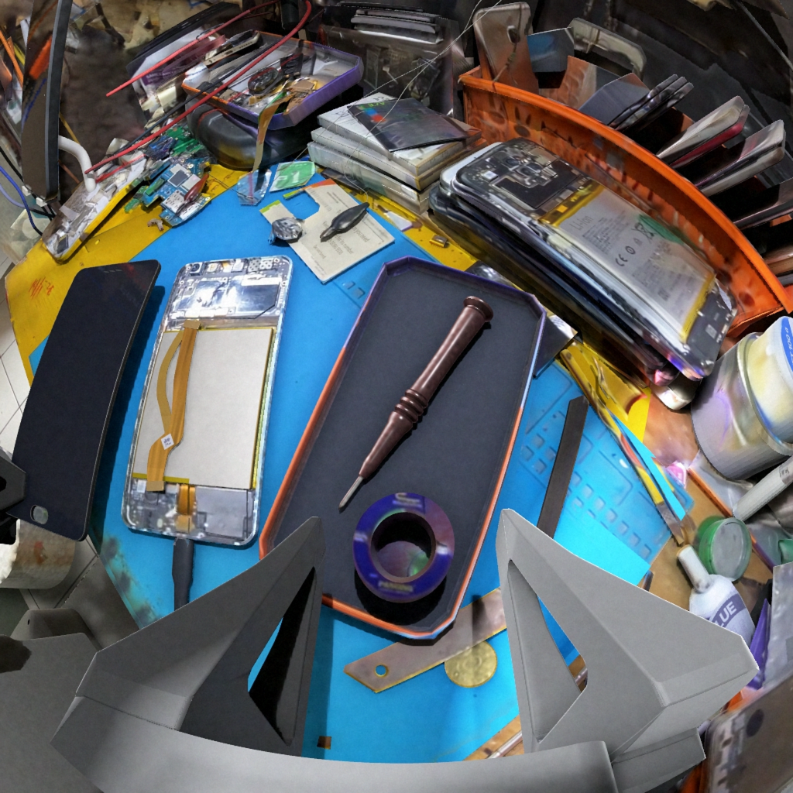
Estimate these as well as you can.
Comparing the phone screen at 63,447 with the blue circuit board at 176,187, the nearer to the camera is the phone screen.
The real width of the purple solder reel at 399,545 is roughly thirty-seven millimetres.
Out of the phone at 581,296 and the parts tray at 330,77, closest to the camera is the phone.
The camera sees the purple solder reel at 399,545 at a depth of one hundred sixty-four millimetres.
